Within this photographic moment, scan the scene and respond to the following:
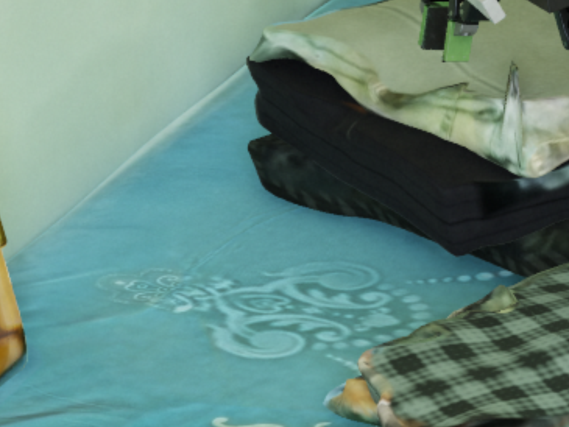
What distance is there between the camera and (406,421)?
11.193 feet

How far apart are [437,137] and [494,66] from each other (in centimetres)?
9.7

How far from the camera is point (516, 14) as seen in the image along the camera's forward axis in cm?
390.5

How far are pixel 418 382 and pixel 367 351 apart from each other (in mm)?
69

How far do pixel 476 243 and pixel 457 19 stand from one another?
0.676 feet

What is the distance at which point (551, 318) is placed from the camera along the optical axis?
139.14 inches

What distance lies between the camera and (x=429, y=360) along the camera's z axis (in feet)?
11.446

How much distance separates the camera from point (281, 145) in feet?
12.896

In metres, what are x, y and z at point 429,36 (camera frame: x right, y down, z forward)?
(0.124, -0.151, 3.684)

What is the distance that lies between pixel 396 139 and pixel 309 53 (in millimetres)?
160

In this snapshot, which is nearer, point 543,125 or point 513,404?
point 513,404

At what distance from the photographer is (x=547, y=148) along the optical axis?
3703 millimetres

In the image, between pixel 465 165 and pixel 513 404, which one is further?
pixel 465 165

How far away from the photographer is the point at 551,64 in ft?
12.503

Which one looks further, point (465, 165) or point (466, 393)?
point (465, 165)

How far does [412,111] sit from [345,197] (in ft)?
0.452

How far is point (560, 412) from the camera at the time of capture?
11.149 ft

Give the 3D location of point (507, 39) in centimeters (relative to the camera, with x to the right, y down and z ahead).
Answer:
(19.9, -15.5, 386.2)

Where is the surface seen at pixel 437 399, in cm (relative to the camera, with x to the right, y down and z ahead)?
(12.1, 14.8, 343.3)

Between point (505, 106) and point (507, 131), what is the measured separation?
0.071 feet

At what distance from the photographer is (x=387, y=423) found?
341.5 centimetres
